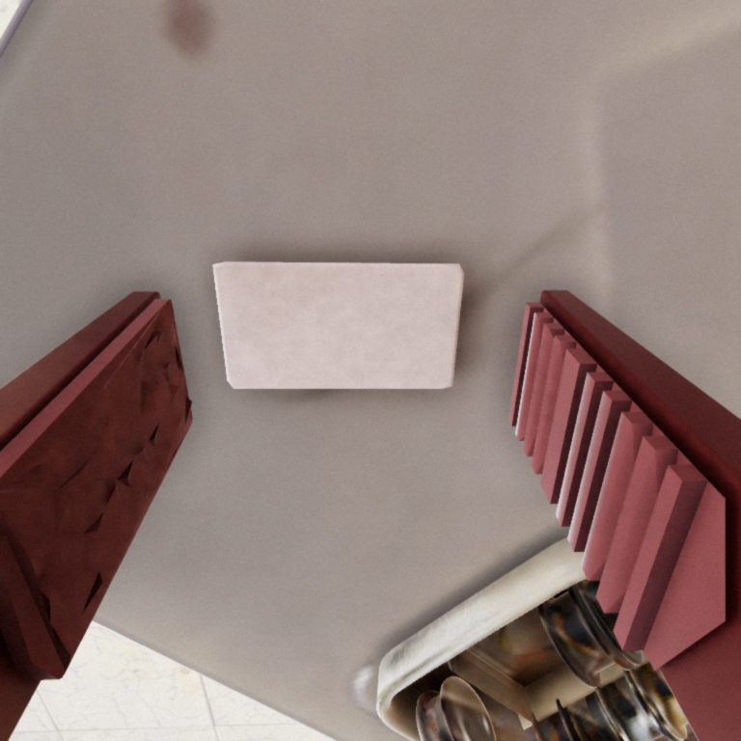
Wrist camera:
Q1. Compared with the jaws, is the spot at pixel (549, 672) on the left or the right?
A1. right

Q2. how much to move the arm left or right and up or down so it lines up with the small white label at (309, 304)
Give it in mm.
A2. 7 to the left, then 5 up

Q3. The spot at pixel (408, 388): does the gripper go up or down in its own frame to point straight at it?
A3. down

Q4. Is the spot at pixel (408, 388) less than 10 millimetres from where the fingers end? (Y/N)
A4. N

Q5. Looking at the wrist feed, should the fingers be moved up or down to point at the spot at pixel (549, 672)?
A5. down

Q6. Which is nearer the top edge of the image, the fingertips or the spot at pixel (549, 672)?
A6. the fingertips

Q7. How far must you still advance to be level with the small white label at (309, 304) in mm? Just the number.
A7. 13

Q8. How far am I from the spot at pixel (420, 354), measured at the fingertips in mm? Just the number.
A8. 18

